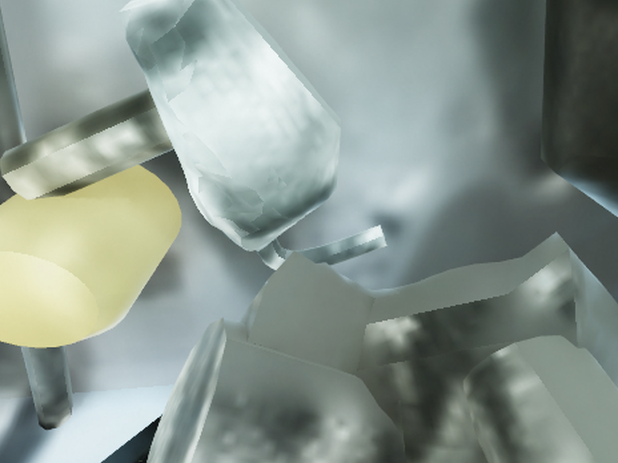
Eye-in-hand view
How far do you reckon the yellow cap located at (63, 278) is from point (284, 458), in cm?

My estimate is 4.7 centimetres.

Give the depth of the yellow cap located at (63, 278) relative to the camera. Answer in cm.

The depth is 6.9 centimetres.

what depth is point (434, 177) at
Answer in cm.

Around 9.2 centimetres.

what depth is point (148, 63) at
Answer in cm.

It's 5.3 centimetres away.

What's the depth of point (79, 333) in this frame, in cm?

The camera is 7.5 centimetres from point (79, 333).

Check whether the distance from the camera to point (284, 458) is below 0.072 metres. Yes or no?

Yes

